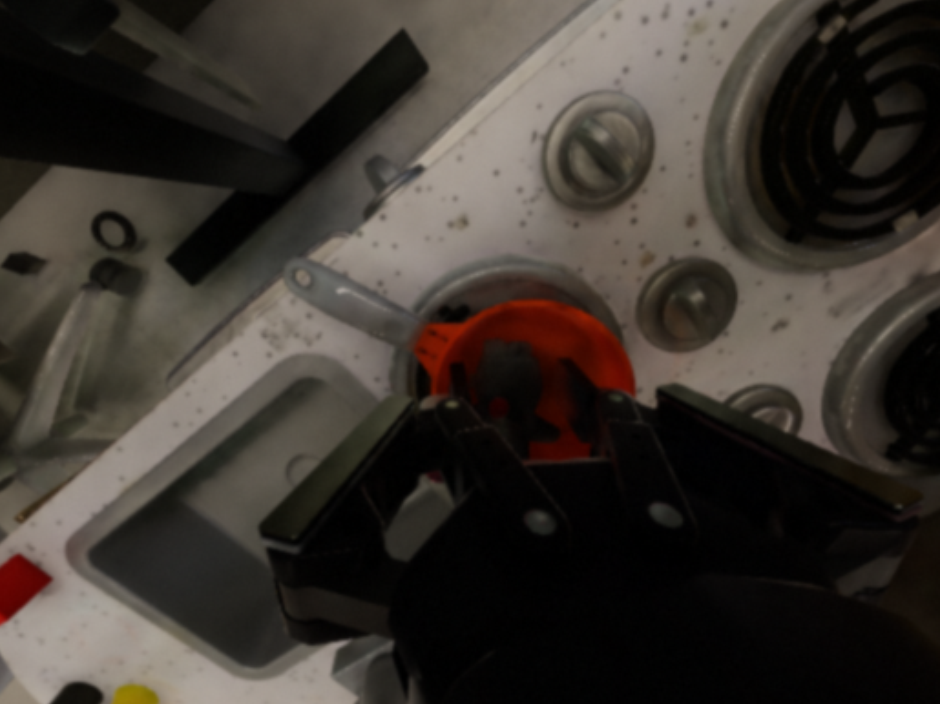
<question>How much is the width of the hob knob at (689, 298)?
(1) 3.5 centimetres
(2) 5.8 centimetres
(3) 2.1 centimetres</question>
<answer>1</answer>
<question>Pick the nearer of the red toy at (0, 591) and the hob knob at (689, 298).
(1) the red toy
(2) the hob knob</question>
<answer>2</answer>
